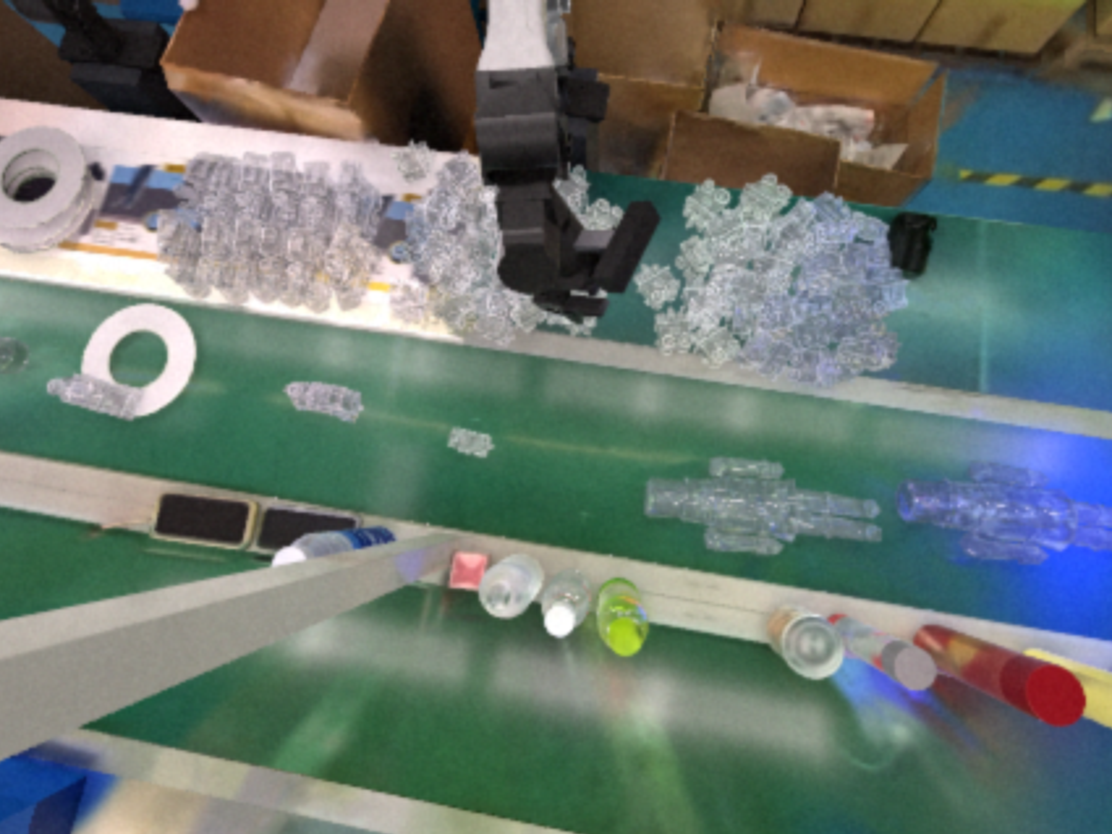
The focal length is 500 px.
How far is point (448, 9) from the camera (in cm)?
100.9
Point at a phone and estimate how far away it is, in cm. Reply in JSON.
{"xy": [223, 518], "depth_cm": 78.1}
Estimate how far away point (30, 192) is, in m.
0.908
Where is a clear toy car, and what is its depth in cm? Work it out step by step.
Location: (888, 299)
Opposite edges: (885, 259), (885, 313)
Span in pixels = 313 − 259 = 54 px
Real span ≈ 7.7 cm
Depth = focal length × real span ÷ span in pixels = 500 × 7.7 ÷ 54 = 71.3 cm
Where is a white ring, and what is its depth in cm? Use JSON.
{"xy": [163, 393], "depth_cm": 82.6}
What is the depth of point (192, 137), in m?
0.913
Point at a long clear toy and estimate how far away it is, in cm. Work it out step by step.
Location: (710, 500)
Opposite edges: (643, 505), (878, 505)
Span in pixels = 878 − 643 = 235 px
Real span ≈ 32.6 cm
Depth = focal length × real span ÷ span in pixels = 500 × 32.6 ÷ 235 = 69.4 cm
